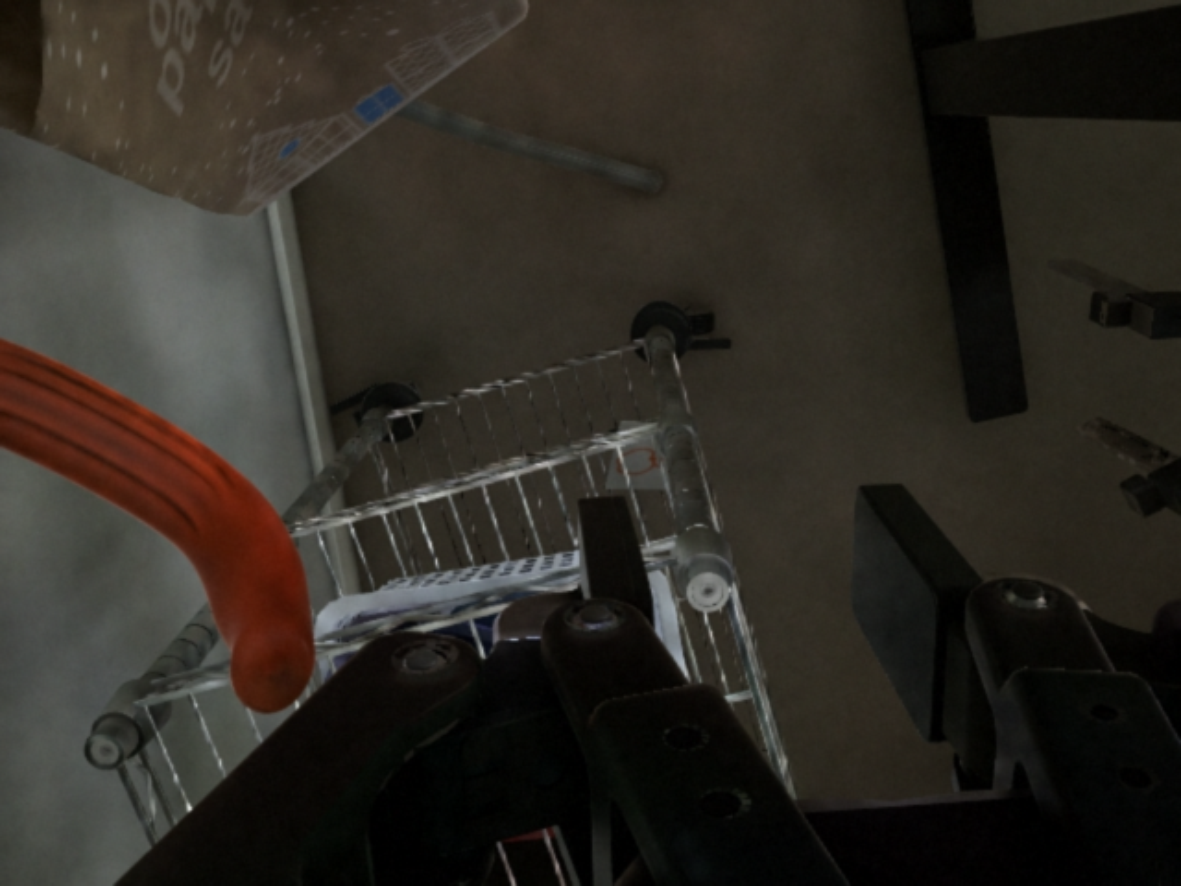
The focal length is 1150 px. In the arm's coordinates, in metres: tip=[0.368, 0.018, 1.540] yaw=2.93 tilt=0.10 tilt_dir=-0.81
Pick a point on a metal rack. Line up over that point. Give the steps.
Metal rack: at (196, 490)
Going straight down, the gripper lands at: (634, 155)
Error right in the picture ~ -0.092 m
Error up in the picture ~ 0.002 m
Picture right, in the arm's axes = (cos(yaw), sin(yaw)) = (cos(2.93), sin(2.93)) = (-0.978, 0.210)
Picture up, in the arm's axes = (-sin(yaw), cos(yaw)) = (-0.210, -0.978)
Move = error right * picture right + error up * picture up = -0.092 * (-0.978, 0.210) + 0.002 * (-0.210, -0.978) = (0.090, -0.021) m
Goal = tip + move = (0.368, 0.018) + (0.090, -0.021) = (0.458, -0.003) m
Length of the move = sqrt(0.090**2 + (-0.021)**2) = 0.092 m
Already lined up (within 0.02 m)? 0.092 >= 0.02, so no
